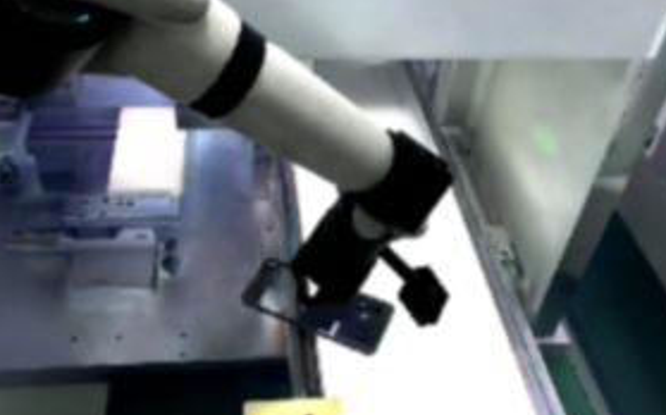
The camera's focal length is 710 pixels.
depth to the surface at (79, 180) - 93cm
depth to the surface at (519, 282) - 90cm
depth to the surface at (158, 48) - 39cm
